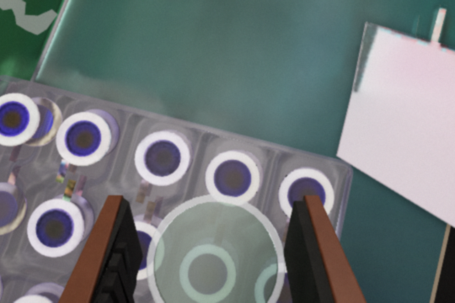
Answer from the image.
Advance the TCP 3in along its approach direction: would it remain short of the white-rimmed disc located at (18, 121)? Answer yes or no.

Yes

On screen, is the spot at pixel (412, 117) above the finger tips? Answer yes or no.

Yes

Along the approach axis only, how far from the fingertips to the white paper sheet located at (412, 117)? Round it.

7in

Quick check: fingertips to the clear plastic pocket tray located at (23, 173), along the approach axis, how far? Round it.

5in

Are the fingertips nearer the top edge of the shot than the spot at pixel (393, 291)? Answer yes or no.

Yes

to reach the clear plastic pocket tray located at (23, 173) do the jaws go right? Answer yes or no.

No

